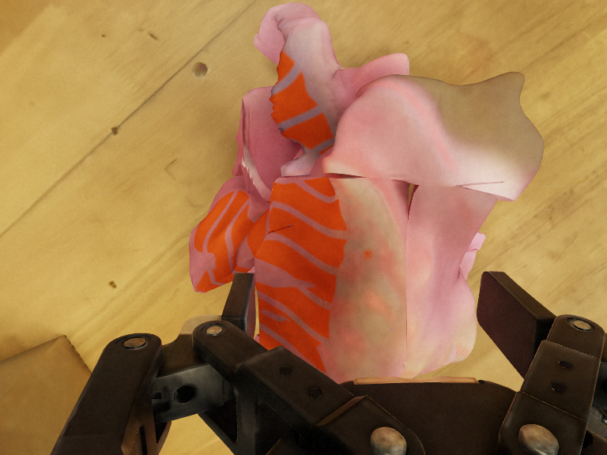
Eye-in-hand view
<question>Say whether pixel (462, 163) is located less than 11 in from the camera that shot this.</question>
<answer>yes</answer>
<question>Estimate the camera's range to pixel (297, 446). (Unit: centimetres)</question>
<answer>7.9 cm</answer>
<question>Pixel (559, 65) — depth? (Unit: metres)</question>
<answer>0.280 m</answer>
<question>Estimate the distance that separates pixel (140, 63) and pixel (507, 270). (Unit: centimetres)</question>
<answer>29.9 cm</answer>
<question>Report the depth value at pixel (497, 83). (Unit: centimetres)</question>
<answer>20.9 cm</answer>
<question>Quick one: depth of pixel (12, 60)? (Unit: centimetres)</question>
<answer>26.8 cm</answer>
